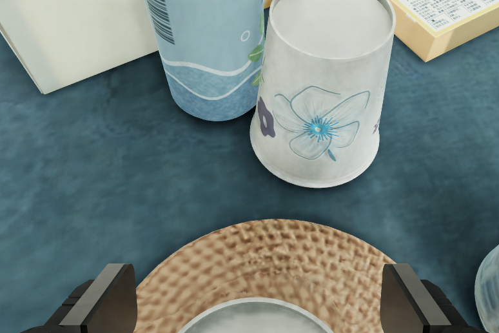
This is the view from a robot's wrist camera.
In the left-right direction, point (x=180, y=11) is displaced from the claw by 34 mm to the left.
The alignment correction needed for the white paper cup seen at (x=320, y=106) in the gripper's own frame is 26 mm to the right and 52 mm up.
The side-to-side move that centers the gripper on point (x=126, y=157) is 75 mm to the left.
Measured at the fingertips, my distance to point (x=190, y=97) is 132 mm.
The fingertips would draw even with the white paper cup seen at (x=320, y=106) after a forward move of 65 mm.
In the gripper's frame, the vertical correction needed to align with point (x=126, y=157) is 19 mm up.
